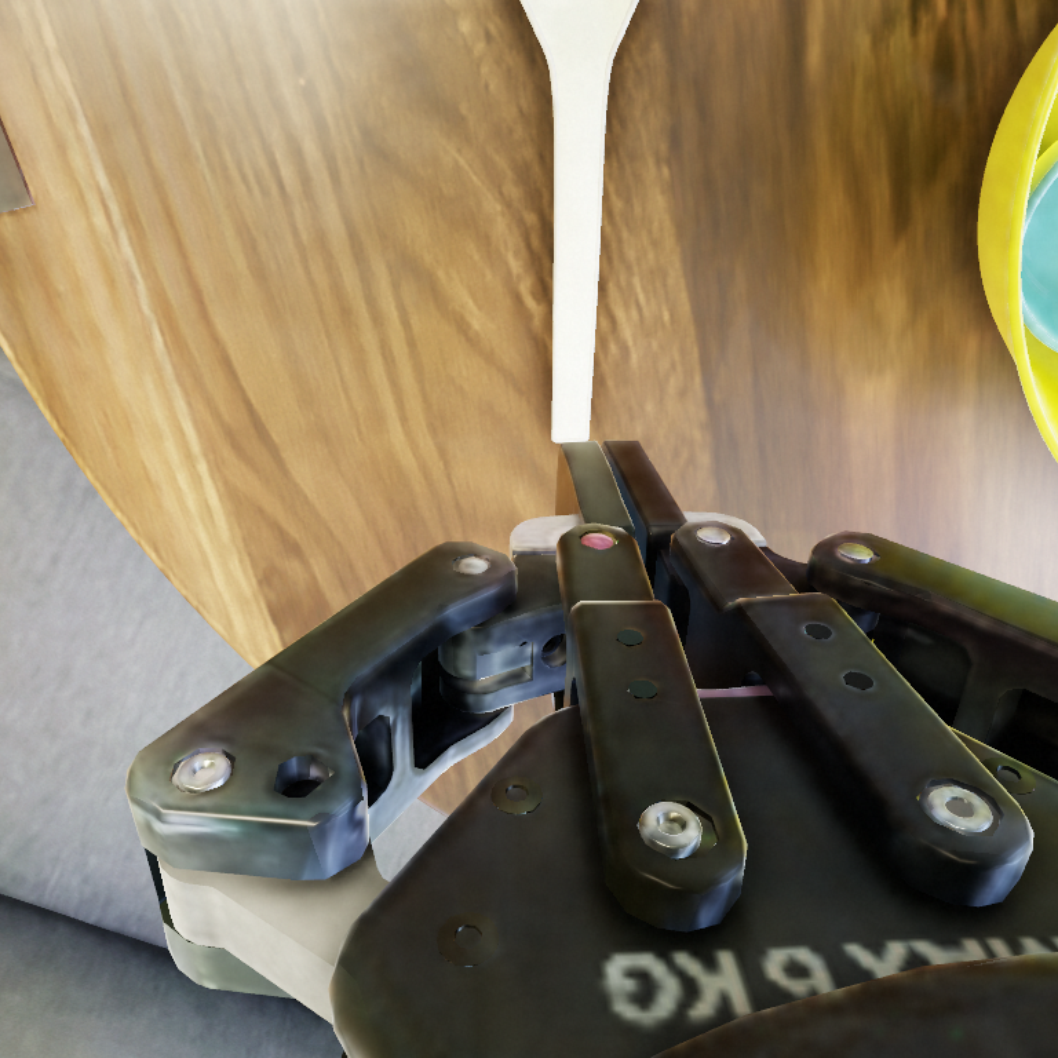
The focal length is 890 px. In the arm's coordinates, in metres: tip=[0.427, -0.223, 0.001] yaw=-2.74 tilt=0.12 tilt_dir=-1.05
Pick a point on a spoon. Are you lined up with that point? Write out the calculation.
Spoon: pixel (565, 46)
Going straight down, the gripper lands at: (543, 394)
Error right in the image ~ 0.002 m
Error up in the image ~ 0.085 m
Image right, in the arm's axes = (cos(yaw), sin(yaw)) = (cos(-2.74), sin(-2.74)) = (-0.920, -0.391)
Image up, in the arm's axes = (-sin(yaw), cos(yaw)) = (0.391, -0.920)
Move = error right * image right + error up * image up = 0.002 * (-0.920, -0.391) + 0.085 * (0.391, -0.920) = (0.031, -0.079) m
New position = tip + move = (0.427, -0.223) + (0.031, -0.079) = (0.458, -0.302) m
Length of the move = sqrt(0.031**2 + (-0.079)**2) = 0.085 m
Lined up (within 0.02 m)? 0.085 >= 0.02, so no
